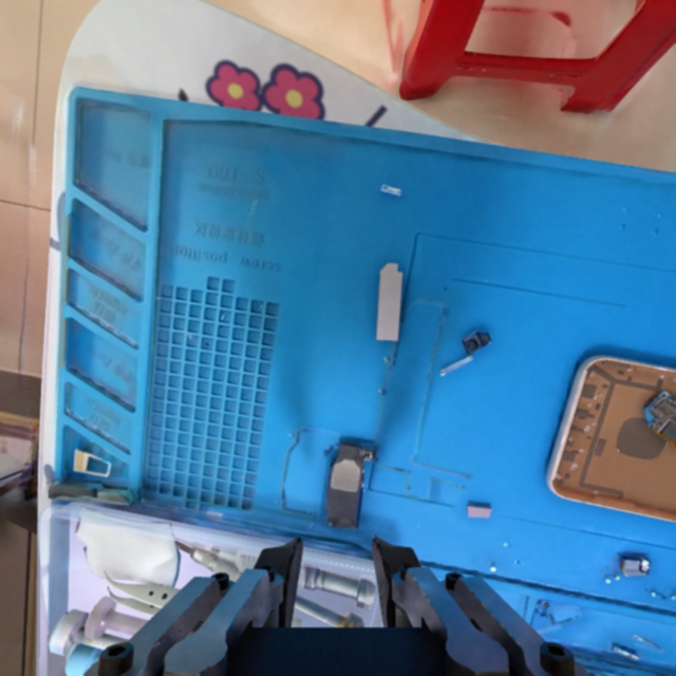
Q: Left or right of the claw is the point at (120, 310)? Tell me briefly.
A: My answer: left.
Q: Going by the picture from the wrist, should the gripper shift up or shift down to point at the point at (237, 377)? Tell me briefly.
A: Up in the wrist-cam view.
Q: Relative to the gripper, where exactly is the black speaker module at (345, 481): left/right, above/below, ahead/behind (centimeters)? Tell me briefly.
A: It needs 0.4 cm to the right, 2.1 cm up and 2.8 cm forward.
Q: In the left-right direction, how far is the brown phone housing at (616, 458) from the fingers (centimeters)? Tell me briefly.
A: 14.0 cm to the right to line up with the brown phone housing at (616, 458).
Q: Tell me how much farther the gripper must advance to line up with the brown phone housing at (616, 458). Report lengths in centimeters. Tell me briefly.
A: The brown phone housing at (616, 458): 1.5 cm.
